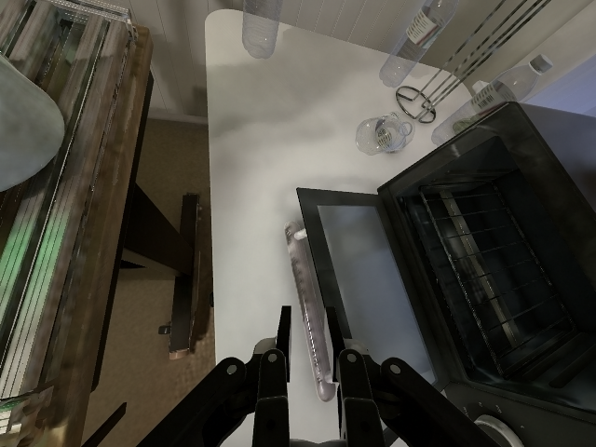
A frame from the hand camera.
What translation of the gripper, in its own frame, lands the fingertips on the surface at column 523, row 367? I need it in mm. Tell me briefly. Answer: Roughly 260 mm right, 122 mm down and 68 mm forward.
left or right of the jaws: the empty bottle at pixel column 395, row 131
Tell me briefly. Answer: Should be right.
Tell me whether the empty bottle at pixel column 395, row 131 is above or below the gripper axis in the wrist view, and how far. I need it in mm. Answer in a sentence. Answer: I'd say 168 mm up.
Find the gripper displacement, left-right and up-down in the camera view, that aligns it with the surface at column 84, row 398. I need it in mm. Answer in a sentence. Answer: Slide 213 mm left and 110 mm down.
In this wrist-cam shot, is the surface at column 420, row 296 on the left or the right side of the fingers? Answer in a sentence. Answer: For the surface at column 420, row 296, it's right.
